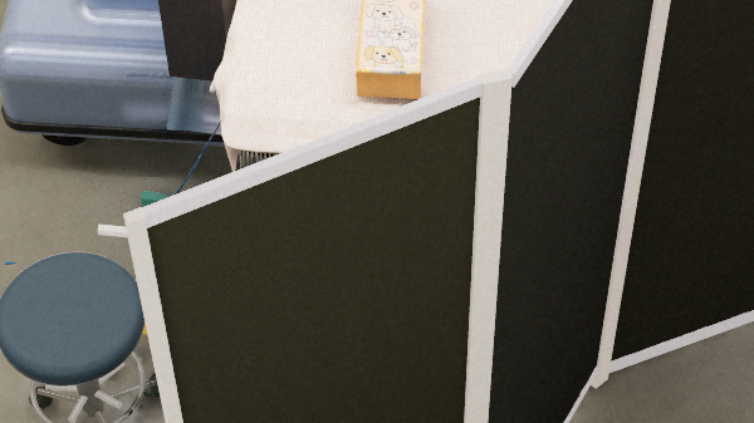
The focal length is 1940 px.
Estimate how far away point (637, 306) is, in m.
4.142
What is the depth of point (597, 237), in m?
3.666
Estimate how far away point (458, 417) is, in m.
3.364
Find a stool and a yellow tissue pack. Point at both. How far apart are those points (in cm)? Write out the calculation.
Stool: at (53, 315), depth ≈ 385.3 cm
Yellow tissue pack: at (381, 6), depth ≈ 392.1 cm
Difference in the image plane ≈ 89.6 cm
Depth difference = 392.1 - 385.3 = 6.8 cm
Straight-line distance = sqrt(difference in the image plane^2 + depth difference^2) = sqrt(89.6^2 + 6.8^2) = 89.9 cm
